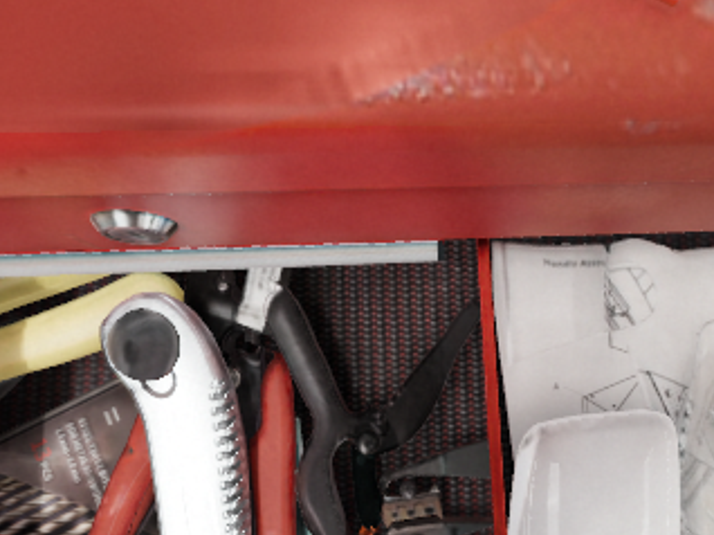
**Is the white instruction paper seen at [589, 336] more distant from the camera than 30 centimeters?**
No

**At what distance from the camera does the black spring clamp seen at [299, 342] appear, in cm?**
25.0 centimeters

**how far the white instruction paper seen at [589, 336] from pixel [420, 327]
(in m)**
0.085 meters

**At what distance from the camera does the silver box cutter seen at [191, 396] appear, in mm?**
237 millimeters

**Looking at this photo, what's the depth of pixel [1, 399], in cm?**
28.9 centimeters

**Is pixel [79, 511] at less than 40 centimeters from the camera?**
Yes

